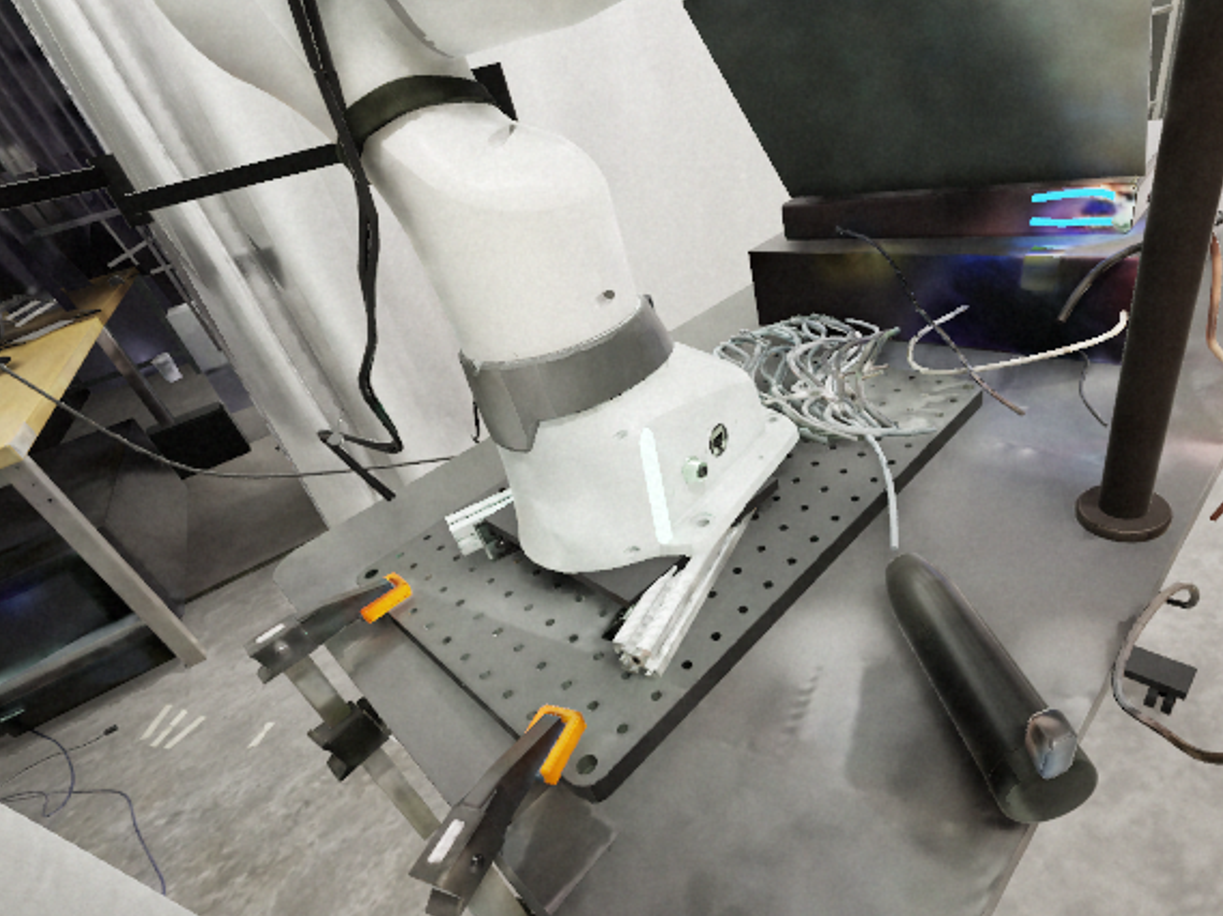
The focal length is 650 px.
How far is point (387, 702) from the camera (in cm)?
41.9
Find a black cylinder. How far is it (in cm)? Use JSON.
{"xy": [1034, 740], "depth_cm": 25.5}
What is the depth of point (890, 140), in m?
0.604
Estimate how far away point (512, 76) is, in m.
1.824
